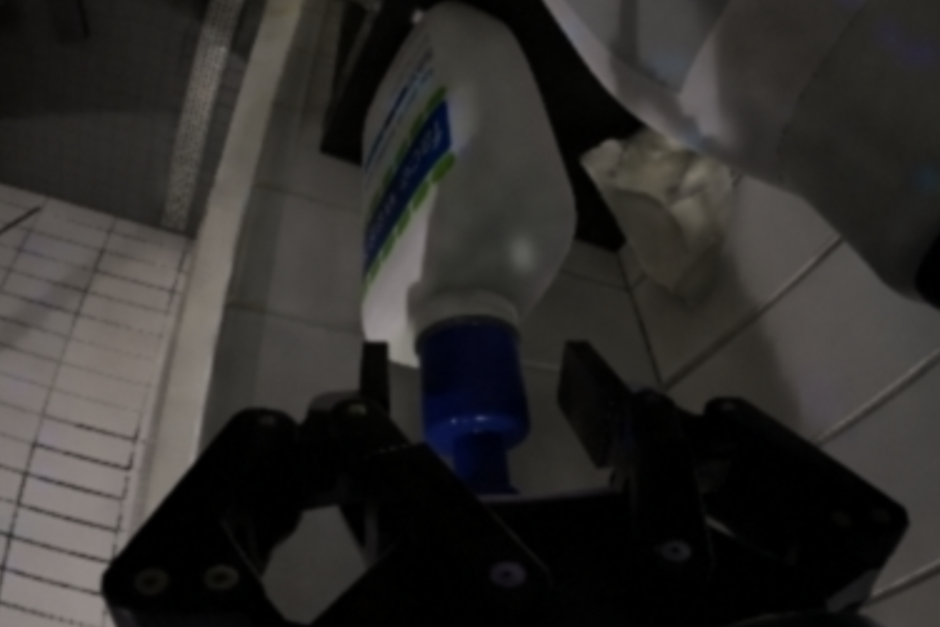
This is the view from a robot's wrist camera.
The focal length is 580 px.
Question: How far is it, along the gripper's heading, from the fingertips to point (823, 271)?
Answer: 4 centimeters

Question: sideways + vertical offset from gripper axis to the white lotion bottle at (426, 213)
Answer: 1 centimeter left / 5 centimeters up

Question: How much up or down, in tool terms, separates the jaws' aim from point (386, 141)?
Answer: 6 centimeters up

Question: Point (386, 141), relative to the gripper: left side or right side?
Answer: left

